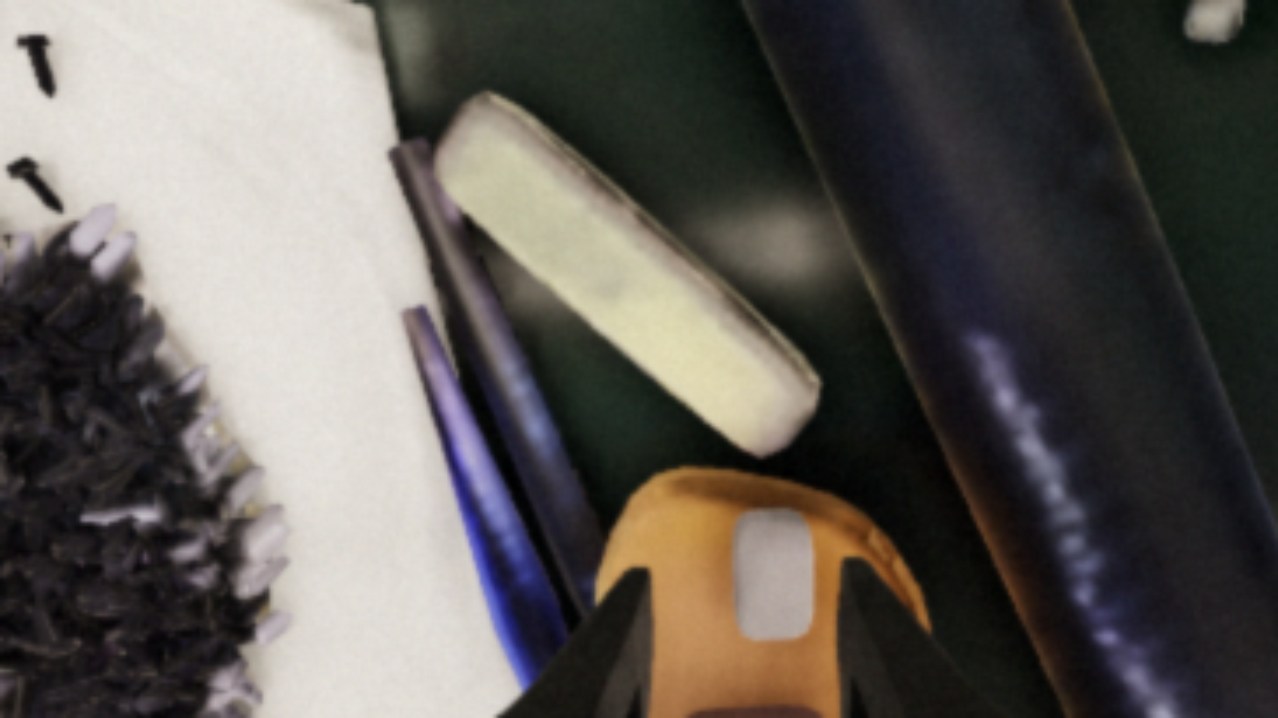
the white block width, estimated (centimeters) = 2
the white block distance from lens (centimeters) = 14
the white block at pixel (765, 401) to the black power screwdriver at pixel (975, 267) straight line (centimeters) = 4
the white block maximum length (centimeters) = 7
